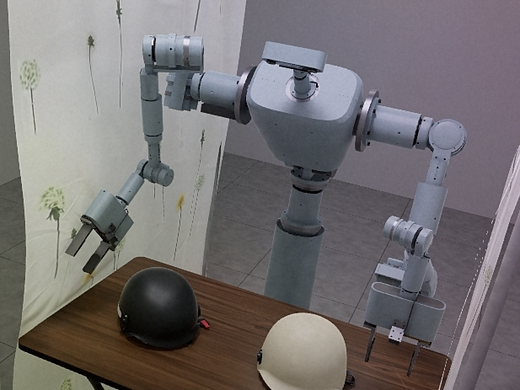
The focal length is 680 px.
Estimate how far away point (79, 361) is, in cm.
166.3
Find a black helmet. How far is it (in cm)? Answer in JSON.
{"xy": [156, 303], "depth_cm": 172.4}
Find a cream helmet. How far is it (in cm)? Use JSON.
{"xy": [311, 350], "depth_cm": 159.1}
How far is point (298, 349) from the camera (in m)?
1.595
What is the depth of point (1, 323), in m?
3.040
